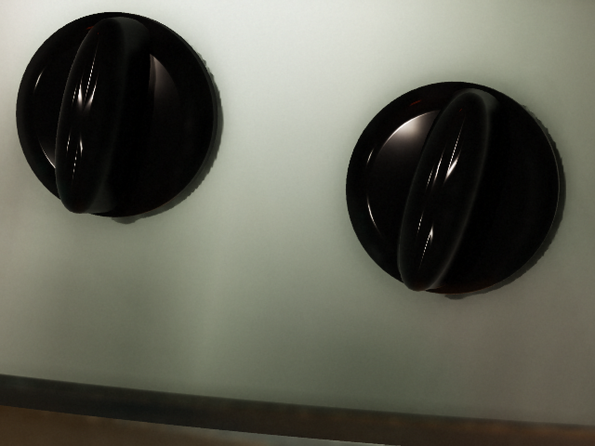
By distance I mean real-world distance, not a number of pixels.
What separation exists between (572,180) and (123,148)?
0.098 meters

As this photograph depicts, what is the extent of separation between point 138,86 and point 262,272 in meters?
0.051

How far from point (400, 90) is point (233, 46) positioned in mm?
39

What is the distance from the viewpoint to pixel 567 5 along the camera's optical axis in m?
0.411

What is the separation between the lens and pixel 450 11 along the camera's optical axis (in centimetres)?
41.6

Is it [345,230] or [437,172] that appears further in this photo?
[345,230]

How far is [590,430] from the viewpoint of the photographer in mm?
417

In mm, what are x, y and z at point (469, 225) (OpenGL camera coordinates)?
(36, 0, -401)

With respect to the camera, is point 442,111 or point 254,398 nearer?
point 442,111

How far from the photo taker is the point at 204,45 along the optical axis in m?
0.426

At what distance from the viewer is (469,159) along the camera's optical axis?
1.279ft

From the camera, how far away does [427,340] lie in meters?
0.422

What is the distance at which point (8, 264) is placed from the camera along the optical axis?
17.26 inches

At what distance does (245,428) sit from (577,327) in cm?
8.6

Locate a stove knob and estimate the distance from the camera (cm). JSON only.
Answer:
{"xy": [471, 150], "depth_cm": 39.0}

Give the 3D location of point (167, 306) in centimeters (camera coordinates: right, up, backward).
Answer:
(-3.0, -1.9, -43.2)

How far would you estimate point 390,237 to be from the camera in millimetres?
413
